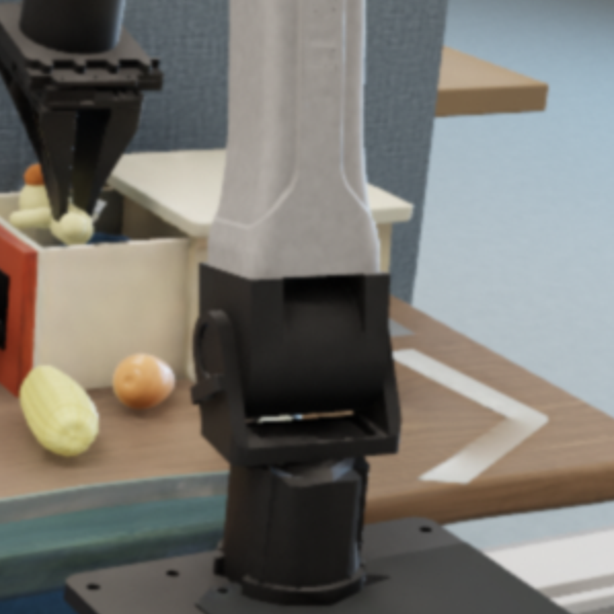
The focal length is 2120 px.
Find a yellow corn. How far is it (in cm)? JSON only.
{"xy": [42, 405], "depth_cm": 112.4}
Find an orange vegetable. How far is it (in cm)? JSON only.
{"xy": [130, 376], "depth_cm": 118.4}
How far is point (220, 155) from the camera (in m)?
1.35
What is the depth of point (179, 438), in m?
1.17
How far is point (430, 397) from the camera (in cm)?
126.5
